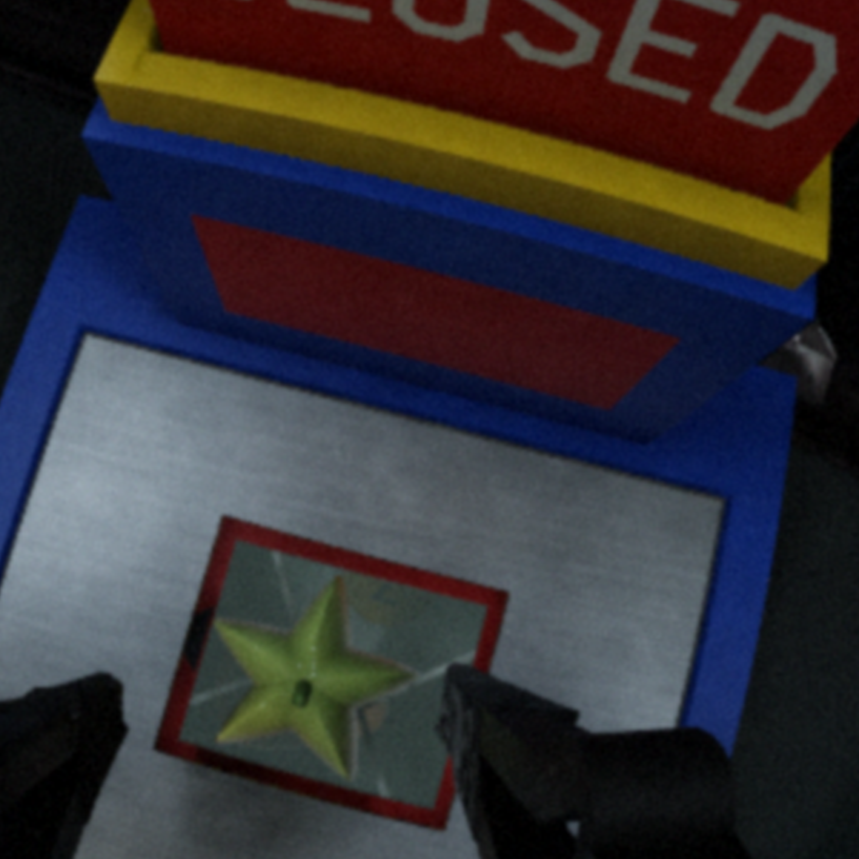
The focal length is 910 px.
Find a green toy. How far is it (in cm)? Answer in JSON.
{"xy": [327, 680], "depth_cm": 18.1}
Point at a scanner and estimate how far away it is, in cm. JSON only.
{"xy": [293, 224], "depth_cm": 15.6}
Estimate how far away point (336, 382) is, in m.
0.227
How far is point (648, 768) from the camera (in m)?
0.098
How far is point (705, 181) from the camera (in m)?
0.126
